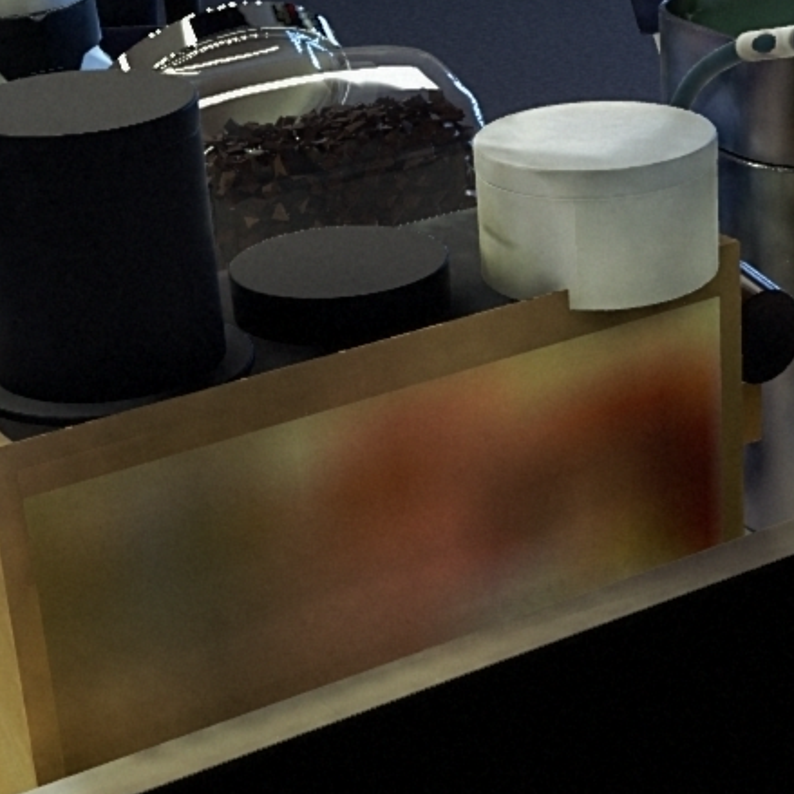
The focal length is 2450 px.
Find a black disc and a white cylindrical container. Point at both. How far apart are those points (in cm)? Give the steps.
Black disc: at (340, 263), depth ≈ 75.8 cm
White cylindrical container: at (603, 217), depth ≈ 74.3 cm
Difference in the image plane ≈ 8.2 cm
Depth difference = 75.8 − 74.3 = 1.5 cm
Total distance = √(difference in the image plane² + depth difference²) = √(8.2² + 1.5²) = 8.3 cm
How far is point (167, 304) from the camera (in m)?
0.690
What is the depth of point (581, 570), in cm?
79.7
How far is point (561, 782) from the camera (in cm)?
77.6
